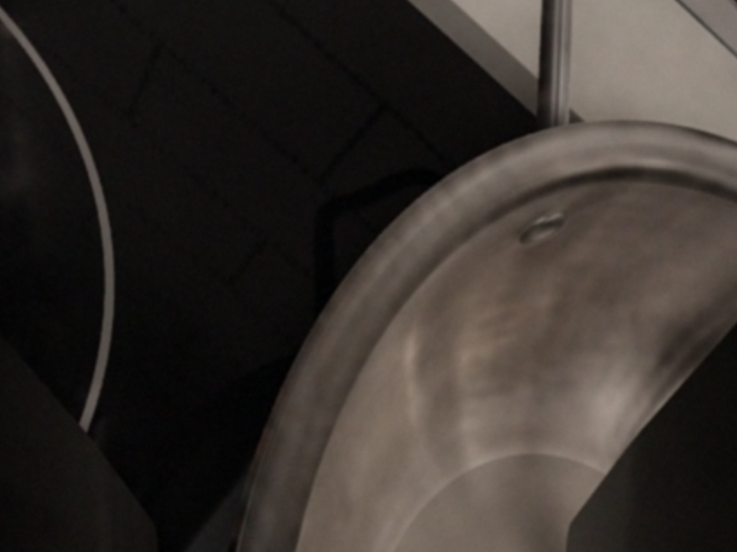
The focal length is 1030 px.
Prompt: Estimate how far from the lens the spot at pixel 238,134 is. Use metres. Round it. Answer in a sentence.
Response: The depth is 0.11 metres.

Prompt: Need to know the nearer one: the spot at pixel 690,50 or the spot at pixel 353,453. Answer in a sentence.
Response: The spot at pixel 353,453 is closest.

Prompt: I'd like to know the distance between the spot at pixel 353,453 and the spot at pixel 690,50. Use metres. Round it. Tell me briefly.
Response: Around 0.10 metres.

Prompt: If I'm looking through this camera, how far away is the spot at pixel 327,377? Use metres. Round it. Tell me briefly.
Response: 0.07 metres.

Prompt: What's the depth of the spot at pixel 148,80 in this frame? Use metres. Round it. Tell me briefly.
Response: 0.11 metres.

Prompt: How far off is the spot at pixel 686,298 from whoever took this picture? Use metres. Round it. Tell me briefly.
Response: Somewhere near 0.11 metres.

